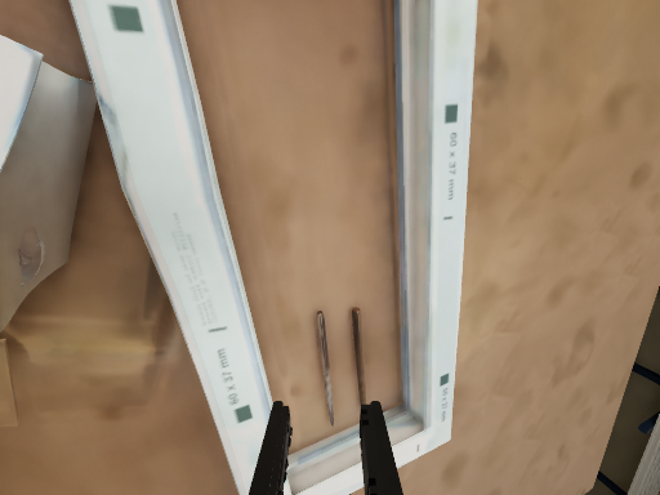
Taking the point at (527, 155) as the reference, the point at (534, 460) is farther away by 247 millimeters.
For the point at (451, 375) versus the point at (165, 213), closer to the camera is the point at (165, 213).
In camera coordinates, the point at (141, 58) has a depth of 149 millimeters.
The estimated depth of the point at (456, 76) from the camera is 218 millimeters.
